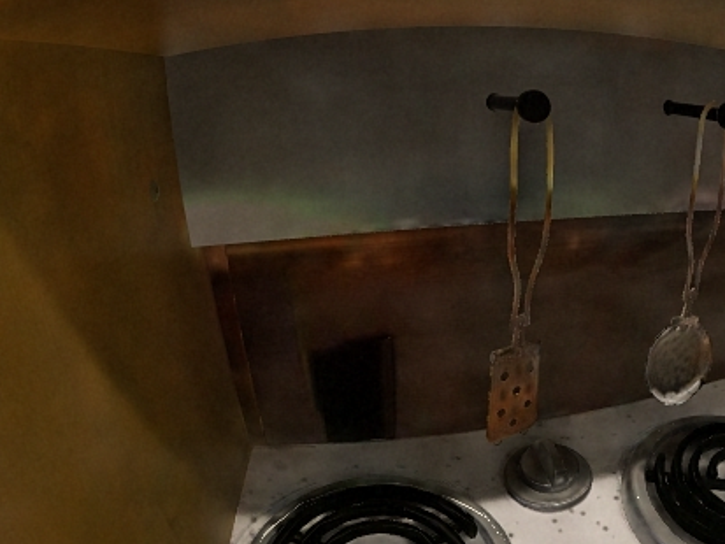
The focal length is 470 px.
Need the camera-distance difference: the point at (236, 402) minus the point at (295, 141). 7.3cm
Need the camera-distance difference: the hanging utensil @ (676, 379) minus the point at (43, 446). 11.5cm
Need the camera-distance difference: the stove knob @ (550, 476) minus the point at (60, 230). 11.4cm
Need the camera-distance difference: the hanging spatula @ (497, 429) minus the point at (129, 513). 7.4cm
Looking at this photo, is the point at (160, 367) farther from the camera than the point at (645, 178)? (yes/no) no
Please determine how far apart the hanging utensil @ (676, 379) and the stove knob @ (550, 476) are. 8.6cm
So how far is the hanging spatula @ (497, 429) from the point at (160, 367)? 14.8cm
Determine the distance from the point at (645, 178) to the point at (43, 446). 26.3cm
